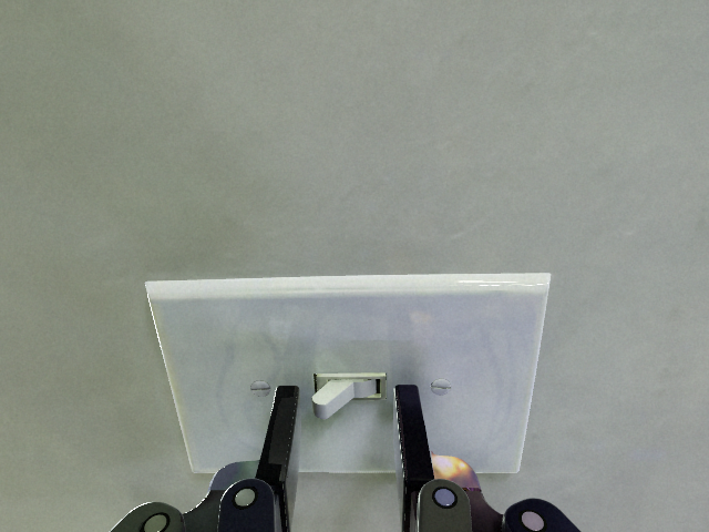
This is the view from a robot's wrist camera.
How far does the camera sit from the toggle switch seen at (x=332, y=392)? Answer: 141mm
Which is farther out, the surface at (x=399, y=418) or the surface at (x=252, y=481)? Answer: the surface at (x=399, y=418)
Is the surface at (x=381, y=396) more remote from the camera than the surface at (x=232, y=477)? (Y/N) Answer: Y
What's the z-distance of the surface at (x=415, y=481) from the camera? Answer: 107mm
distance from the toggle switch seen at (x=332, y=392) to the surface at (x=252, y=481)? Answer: 43mm
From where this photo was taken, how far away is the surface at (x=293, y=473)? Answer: 120mm
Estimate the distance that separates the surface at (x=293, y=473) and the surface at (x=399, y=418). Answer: 33mm
